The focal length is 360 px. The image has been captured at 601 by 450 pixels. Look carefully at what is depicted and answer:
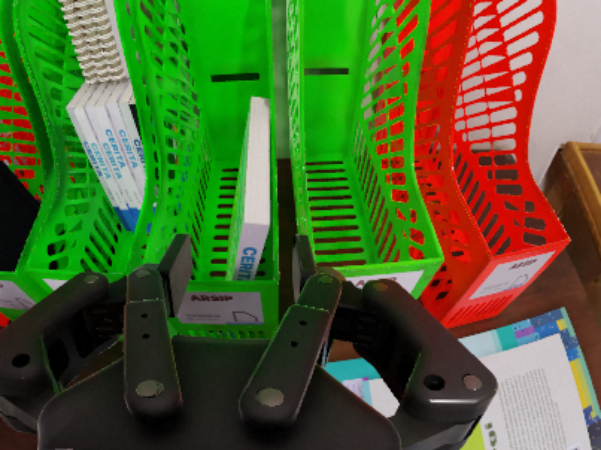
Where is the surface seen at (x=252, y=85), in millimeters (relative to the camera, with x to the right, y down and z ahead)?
(-49, -147, 354)

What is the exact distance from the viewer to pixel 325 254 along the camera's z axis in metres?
0.361

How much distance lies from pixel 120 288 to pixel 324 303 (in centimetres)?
7.1

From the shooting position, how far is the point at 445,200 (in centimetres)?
40.4

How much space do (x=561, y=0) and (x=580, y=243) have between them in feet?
2.473

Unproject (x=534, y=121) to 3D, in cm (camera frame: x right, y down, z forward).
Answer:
(35.6, -14.5, 44.1)

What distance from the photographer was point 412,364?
104mm

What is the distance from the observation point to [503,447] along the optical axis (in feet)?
0.744

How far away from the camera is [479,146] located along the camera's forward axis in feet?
1.557

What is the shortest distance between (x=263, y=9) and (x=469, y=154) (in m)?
0.255

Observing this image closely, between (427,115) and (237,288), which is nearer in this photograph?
(237,288)

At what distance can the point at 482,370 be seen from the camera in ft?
0.259

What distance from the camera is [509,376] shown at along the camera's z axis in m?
0.266

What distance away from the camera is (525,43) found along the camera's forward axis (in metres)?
0.340

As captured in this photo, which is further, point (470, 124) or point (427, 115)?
point (470, 124)

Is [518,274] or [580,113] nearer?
[518,274]

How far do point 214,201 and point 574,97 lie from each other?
0.544 metres
